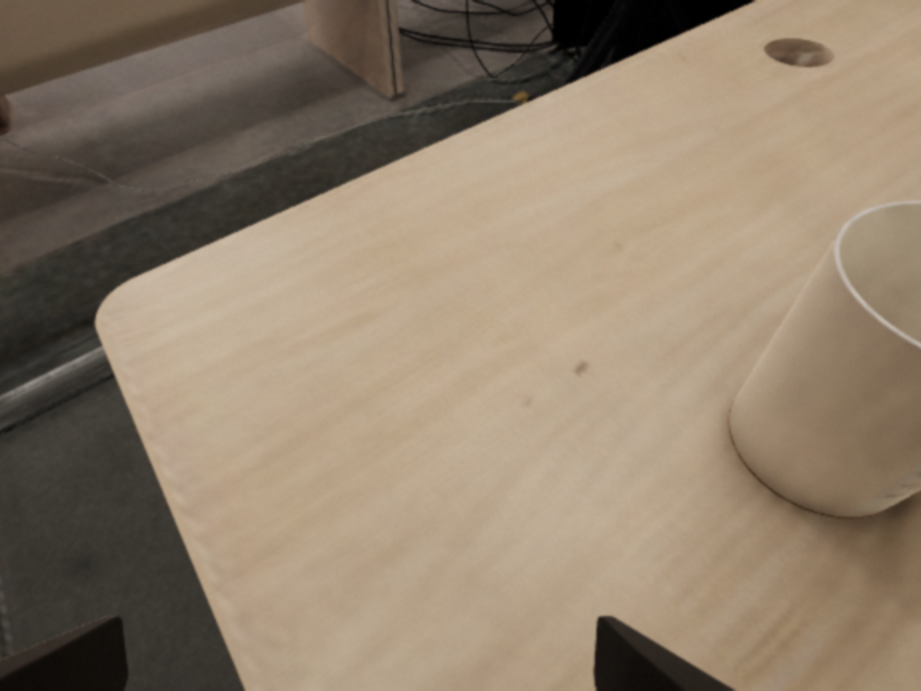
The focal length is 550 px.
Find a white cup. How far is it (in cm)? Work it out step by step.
Position in the image: (905, 314)
Opposite edges: (883, 204), (883, 510)
Span in pixels = 510 - 204 = 306 px
True span ≈ 10.9 cm
Distance from the camera = focal length * true span / span in pixels = 550 * 10.9 / 306 = 19.6 cm
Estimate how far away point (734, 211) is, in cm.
33.0
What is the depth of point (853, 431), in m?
0.178
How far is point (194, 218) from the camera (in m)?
1.364
